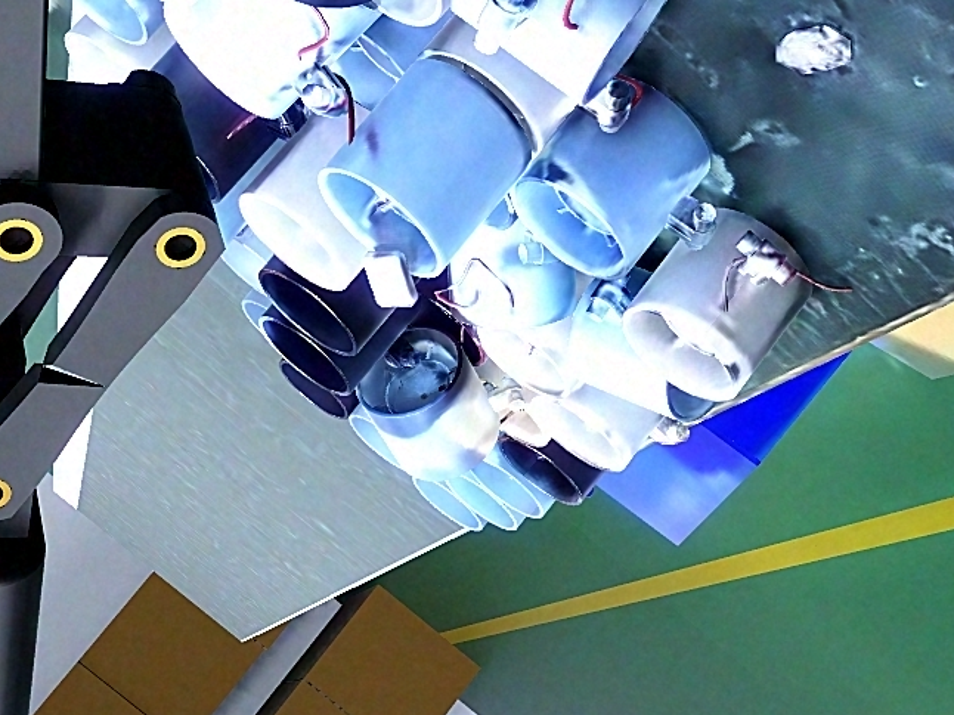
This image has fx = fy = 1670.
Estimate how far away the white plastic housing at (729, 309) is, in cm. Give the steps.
Physical span: about 7.7 cm
Edge pixels: (673, 384), (784, 239)
Span in pixels = sqrt((784 - 673)^2 + (384 - 239)^2) = 183 px
Depth = focal length * physical span / span in pixels = 1670 * 7.7 / 183 = 70.3 cm
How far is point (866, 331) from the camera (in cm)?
67.7
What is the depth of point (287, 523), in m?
1.770
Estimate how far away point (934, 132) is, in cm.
54.6
